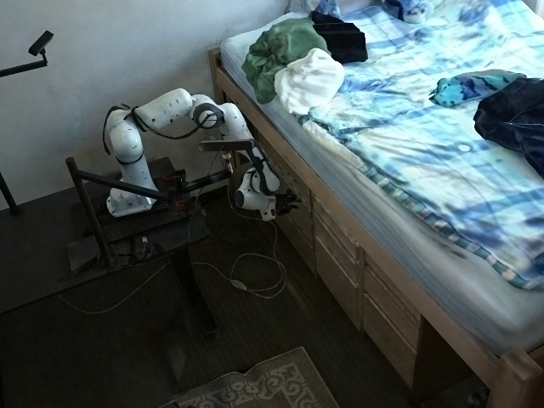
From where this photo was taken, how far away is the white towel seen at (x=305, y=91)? 8.1 ft.
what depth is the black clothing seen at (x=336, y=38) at 8.8 ft.
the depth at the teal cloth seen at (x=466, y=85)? 7.9 ft.
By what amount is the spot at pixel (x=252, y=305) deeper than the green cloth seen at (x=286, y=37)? 1.5 ft.
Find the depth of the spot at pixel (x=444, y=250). 6.1 ft.
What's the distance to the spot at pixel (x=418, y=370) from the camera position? 8.1 ft.
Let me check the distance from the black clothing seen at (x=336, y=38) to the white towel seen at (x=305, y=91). 1.2 ft.
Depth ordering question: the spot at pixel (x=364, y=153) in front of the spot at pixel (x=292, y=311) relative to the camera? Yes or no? Yes.
